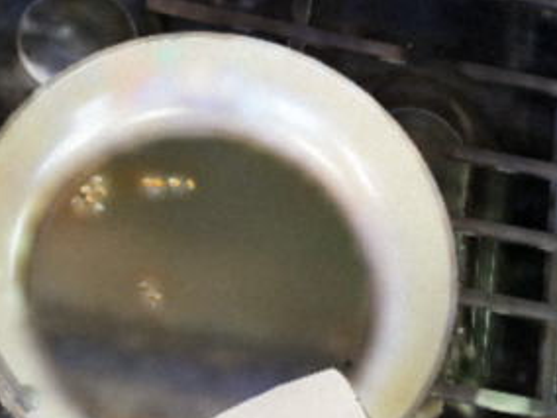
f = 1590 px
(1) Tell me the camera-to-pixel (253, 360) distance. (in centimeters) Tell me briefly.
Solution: Estimated at 87.9 cm.
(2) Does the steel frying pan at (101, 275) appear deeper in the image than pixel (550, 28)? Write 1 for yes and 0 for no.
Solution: 0
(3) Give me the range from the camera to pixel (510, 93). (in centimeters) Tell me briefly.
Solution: Around 102.5 cm.
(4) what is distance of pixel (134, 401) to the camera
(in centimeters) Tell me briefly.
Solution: Pixel (134, 401) sits about 86.0 cm away.
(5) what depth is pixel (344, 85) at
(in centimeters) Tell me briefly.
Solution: I'd estimate 89.5 cm.
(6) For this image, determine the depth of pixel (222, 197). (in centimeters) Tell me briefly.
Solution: 91.1 cm from the camera.
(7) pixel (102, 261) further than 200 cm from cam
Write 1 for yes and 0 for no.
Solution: 0
